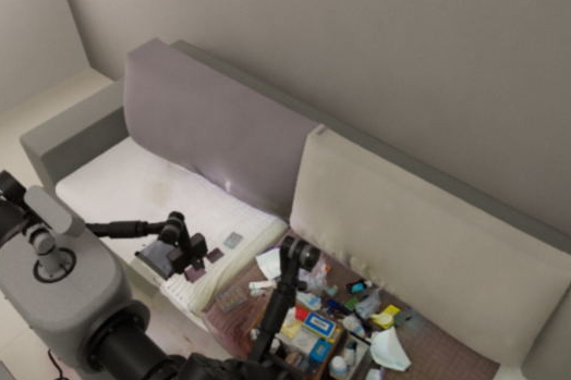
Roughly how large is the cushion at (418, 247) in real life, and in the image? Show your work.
Physical span ≈ 89.9 cm
Edge pixels: (296, 184), (550, 316)
Span in pixels = √((550 - 296)² + (316 - 184)²) = 286 px
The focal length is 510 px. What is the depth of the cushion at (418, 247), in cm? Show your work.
Depth = focal length · physical span / span in pixels = 510 · 89.9 / 286 = 160.3 cm
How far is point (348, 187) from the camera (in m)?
1.757
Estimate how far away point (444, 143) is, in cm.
182.4
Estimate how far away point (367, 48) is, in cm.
181.6
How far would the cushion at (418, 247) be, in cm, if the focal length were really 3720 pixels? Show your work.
Depth = focal length · physical span / span in pixels = 3720 · 89.9 / 286 = 1169.3 cm
